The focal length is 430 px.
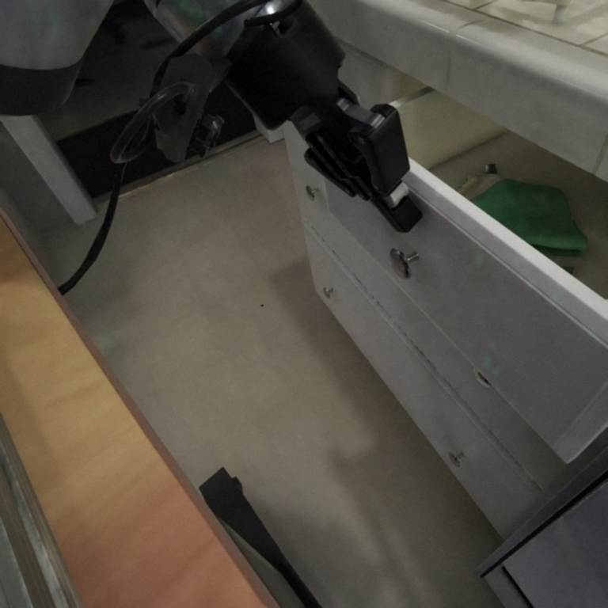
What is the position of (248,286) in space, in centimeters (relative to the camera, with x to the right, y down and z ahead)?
(-19.0, -6.1, 147.2)

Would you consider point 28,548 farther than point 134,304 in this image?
No

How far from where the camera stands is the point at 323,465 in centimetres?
106.0

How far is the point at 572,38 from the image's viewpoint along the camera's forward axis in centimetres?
31.9

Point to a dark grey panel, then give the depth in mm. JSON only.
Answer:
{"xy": [507, 587], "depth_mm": 652}

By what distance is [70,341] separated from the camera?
0.25 meters

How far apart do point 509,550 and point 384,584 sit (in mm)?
360

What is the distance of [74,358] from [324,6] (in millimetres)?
488

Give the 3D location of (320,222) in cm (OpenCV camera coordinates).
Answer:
(3.5, -17.5, 93.0)

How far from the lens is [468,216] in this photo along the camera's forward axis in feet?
0.99

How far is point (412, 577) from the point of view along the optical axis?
89.2 centimetres

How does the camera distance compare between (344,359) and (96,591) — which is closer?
(96,591)

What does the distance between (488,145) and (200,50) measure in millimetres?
408

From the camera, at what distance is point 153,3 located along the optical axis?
263 millimetres

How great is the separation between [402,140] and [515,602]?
718 mm

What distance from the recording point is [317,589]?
0.91m

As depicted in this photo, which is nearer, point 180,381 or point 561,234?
point 561,234

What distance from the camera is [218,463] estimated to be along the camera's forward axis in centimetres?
110.5
